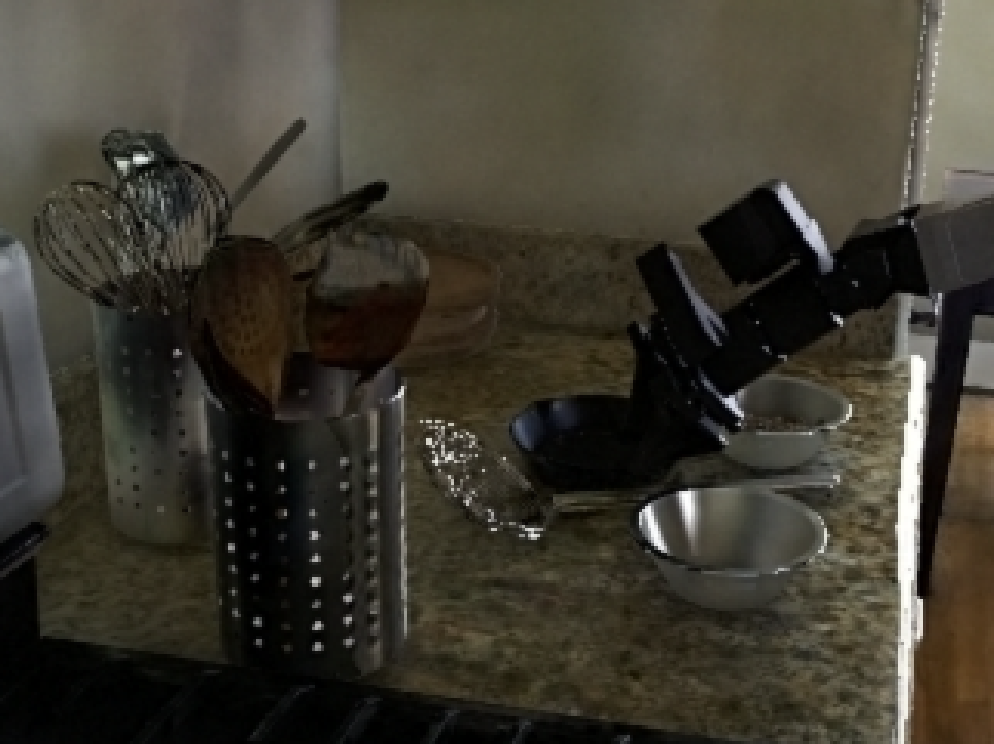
Input: To pick up the dish located at (x=754, y=547), how wide is it across?
Output: 12.6cm
Input: How far off is the black stovetop from whoever took this picture?
Output: 82.4cm
Input: Which is the closer of the two, the dish located at (x=754, y=547) or the dark brown wooden utensil located at (x=229, y=384)?
Output: The dark brown wooden utensil
